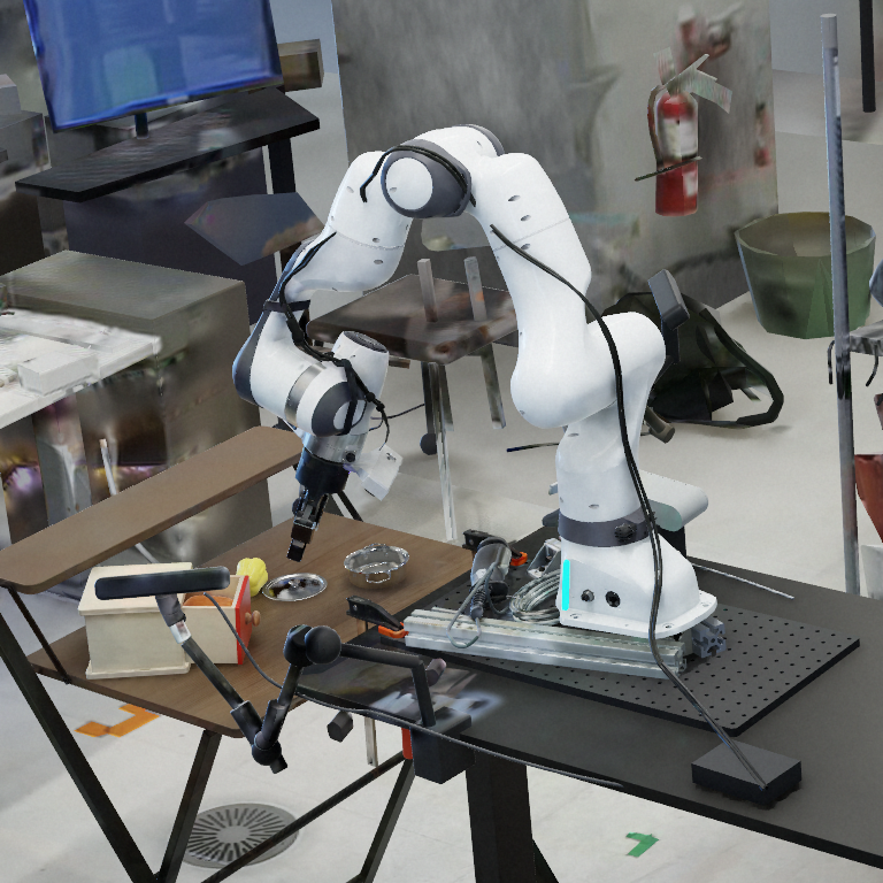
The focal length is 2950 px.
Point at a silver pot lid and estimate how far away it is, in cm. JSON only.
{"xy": [289, 583], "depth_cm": 448.1}
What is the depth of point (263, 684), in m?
4.19
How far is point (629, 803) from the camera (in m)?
5.24
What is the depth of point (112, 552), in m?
4.38
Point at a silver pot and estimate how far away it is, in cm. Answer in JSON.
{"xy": [383, 565], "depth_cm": 453.5}
